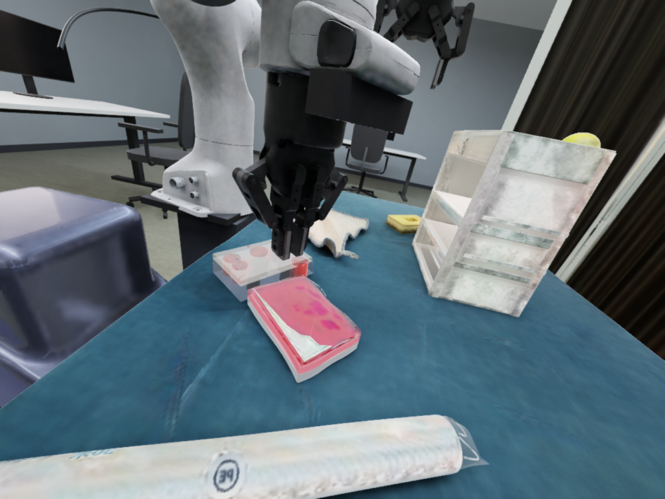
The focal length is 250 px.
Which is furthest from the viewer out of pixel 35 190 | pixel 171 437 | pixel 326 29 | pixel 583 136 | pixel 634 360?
pixel 35 190

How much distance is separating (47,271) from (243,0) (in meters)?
0.480

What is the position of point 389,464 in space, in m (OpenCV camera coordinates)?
(0.036, 0.137, 0.160)

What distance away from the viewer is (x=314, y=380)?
0.236 meters

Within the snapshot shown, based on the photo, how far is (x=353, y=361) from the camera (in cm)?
26.3

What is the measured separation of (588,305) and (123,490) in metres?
0.679

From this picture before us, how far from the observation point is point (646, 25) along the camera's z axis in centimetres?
81.5

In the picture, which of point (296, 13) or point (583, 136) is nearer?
point (296, 13)

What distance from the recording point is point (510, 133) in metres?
0.293

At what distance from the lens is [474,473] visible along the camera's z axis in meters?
0.191

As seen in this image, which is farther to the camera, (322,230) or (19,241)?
(322,230)

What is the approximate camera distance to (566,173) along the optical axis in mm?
301

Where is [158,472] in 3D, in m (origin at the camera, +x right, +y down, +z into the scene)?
(-0.093, 0.119, 0.133)

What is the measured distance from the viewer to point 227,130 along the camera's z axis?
46.5 cm

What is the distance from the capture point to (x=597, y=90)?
0.924 m

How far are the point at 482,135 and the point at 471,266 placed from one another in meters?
0.186

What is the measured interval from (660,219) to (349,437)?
3.853 ft
